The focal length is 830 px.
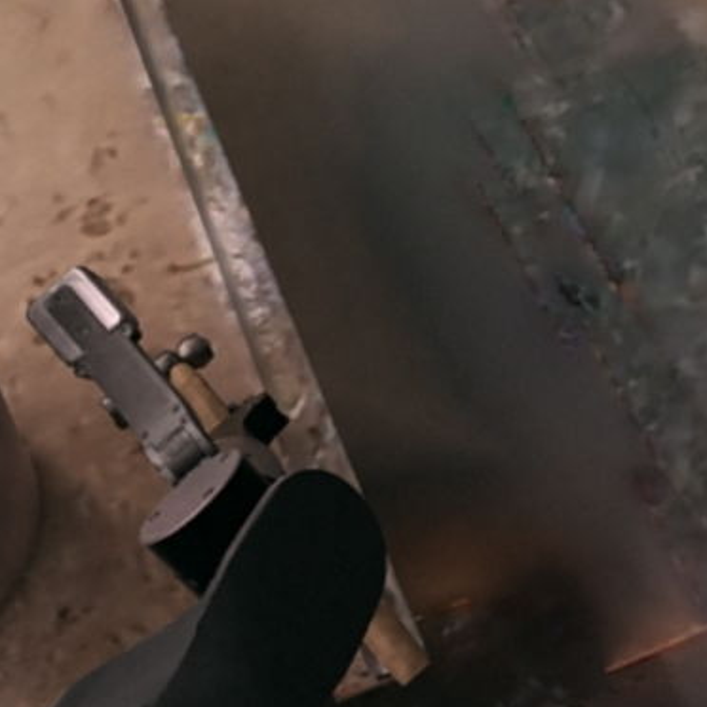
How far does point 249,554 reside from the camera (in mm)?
299

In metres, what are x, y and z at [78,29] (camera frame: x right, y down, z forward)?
(-0.288, -0.331, 0.916)

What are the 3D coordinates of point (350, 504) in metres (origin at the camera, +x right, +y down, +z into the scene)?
(-0.003, 0.065, 0.345)

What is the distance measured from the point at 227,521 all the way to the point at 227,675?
0.242 ft

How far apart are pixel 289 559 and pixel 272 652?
36 millimetres

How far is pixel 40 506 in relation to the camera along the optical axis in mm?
643

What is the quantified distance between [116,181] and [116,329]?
0.419 meters

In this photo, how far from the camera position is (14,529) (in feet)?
1.872

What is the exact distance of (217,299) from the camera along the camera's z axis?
2.498ft

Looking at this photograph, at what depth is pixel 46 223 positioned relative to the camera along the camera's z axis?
78.3cm

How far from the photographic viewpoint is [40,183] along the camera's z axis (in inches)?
31.72

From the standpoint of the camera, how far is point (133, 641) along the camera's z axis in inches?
23.51

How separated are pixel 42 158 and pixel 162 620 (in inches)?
18.18

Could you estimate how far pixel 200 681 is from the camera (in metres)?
0.273

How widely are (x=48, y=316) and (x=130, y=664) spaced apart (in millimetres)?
224

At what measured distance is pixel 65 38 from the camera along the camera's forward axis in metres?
0.906

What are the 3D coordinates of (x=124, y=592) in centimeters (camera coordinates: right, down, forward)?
(-17.5, 18.1, 61.5)
